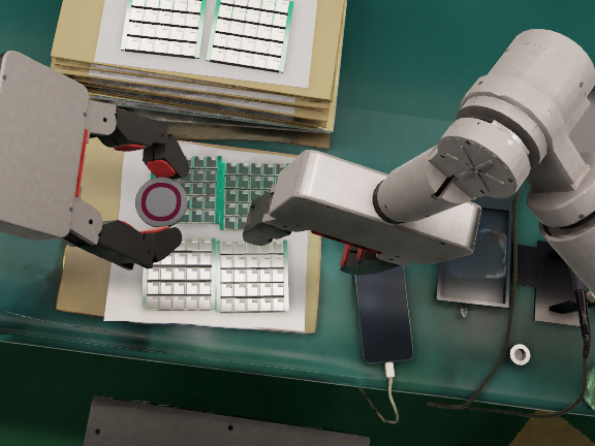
Along the camera's viewing axis, the circuit board panel at (204,295) is 1.121 metres out.
Comparing point (327,394) and the white paper sheet at (129,307), the more distant object is point (327,394).
The camera depth at the black phone at (394,345) is 1.124 metres.
From where the picture was taken, point (122,297) is about 1.113 metres away.
From the lens, point (313,444) is about 1.437 metres away.
